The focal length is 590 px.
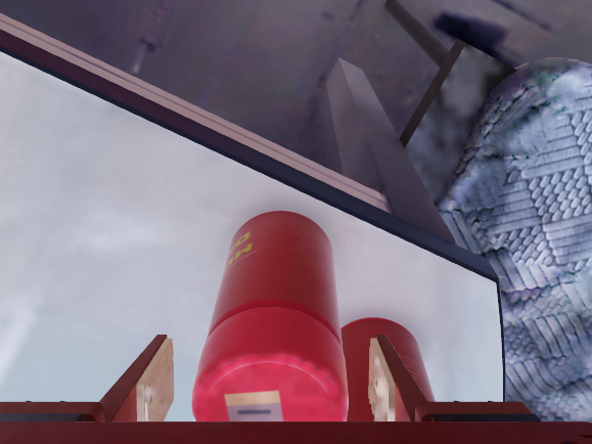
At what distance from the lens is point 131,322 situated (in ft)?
0.948

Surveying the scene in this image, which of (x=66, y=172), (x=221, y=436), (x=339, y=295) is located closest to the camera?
(x=221, y=436)

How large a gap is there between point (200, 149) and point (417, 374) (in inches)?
5.25

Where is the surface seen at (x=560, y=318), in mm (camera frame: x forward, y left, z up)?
(621, -280, -102)

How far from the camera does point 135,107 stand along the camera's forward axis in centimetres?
24.7

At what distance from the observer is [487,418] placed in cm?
12.8

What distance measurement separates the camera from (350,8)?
93.4 cm

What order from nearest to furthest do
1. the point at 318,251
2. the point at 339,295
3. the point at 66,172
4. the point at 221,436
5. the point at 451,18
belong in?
the point at 221,436, the point at 318,251, the point at 66,172, the point at 339,295, the point at 451,18

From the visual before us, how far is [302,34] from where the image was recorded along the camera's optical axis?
37.43 inches

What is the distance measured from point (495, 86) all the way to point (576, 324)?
0.272 m

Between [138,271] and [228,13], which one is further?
[228,13]

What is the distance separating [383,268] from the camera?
0.275m

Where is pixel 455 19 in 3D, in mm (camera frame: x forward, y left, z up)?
(939, -256, 324)

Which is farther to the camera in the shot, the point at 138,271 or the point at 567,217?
the point at 567,217

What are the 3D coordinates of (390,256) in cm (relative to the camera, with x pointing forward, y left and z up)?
(27.2, -4.4, -1.6)

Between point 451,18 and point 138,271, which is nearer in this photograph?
point 138,271

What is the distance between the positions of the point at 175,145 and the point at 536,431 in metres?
0.183

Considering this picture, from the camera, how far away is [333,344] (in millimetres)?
185

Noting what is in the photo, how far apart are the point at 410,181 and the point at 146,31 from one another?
65.2 cm

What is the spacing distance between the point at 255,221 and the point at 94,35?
2.709 ft

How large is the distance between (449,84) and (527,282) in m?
0.221

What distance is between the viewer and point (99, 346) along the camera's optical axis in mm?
295

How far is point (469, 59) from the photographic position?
1.755 feet
